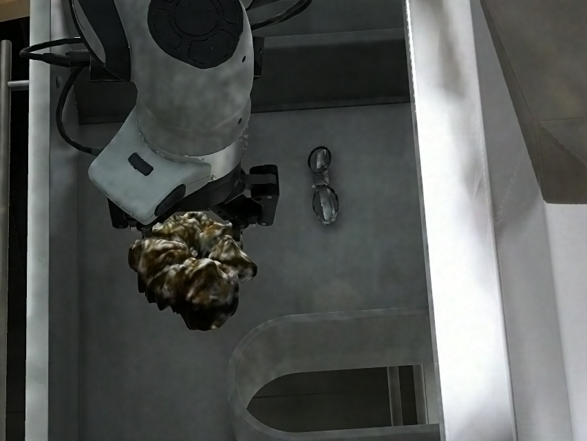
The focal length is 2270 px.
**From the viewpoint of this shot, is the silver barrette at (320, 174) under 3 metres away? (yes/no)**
Yes

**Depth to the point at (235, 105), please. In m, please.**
1.68 metres

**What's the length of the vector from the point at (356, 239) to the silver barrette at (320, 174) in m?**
0.07 metres

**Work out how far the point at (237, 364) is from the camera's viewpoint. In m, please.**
1.90 metres

